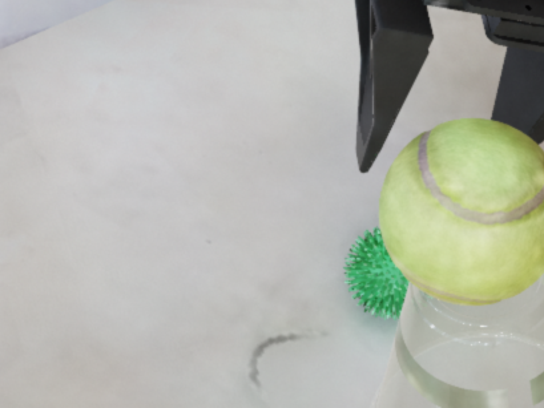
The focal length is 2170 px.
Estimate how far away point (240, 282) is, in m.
0.90
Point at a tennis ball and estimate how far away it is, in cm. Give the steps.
Position in the image: (466, 180)
Opposite edges: (472, 118), (472, 305)
Size in the image = 305 - 118 = 187 px
True size ≈ 6.3 cm
Depth = focal length · true size / size in the image = 2170 · 6.3 / 187 = 73.1 cm
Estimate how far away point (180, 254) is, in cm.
91.4
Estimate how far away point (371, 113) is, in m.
0.82
